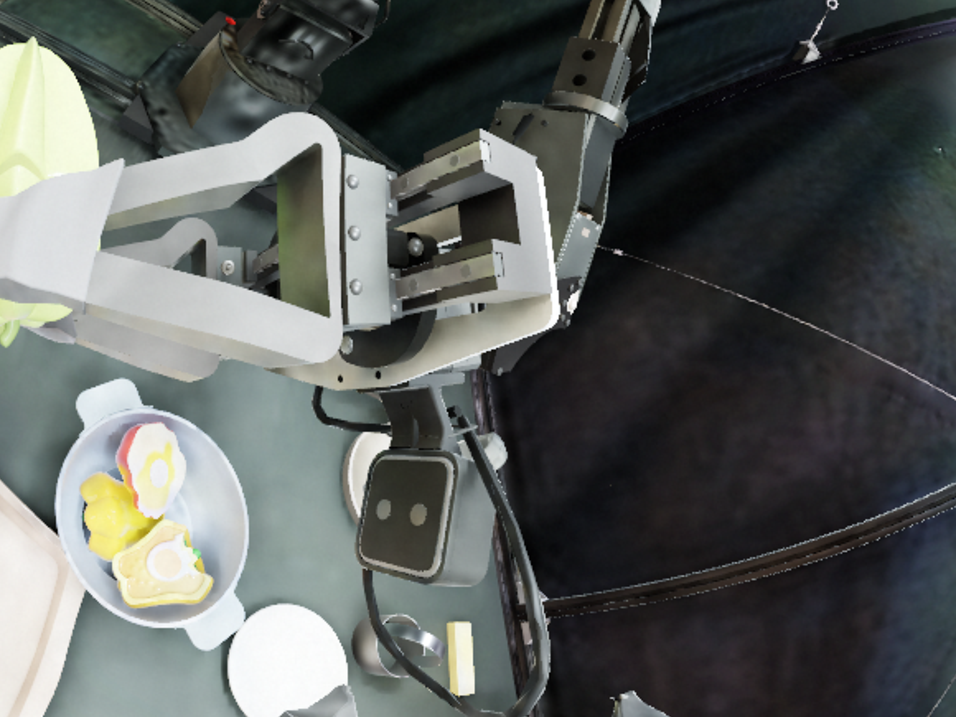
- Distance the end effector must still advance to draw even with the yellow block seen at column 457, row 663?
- About 24.4 centimetres
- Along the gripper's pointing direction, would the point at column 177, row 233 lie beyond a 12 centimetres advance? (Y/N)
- N
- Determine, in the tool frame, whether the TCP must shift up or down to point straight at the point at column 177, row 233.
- Up
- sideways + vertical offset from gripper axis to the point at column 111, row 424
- Left 21.4 centimetres, then up 3.1 centimetres
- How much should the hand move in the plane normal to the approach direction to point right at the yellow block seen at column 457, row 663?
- Left 4.6 centimetres, then down 25.9 centimetres
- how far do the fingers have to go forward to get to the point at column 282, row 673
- About 12.7 centimetres
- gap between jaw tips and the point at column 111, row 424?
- About 24.0 centimetres
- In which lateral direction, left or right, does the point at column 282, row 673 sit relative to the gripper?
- Left
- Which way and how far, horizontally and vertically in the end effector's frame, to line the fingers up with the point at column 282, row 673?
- Left 15.5 centimetres, then down 16.2 centimetres
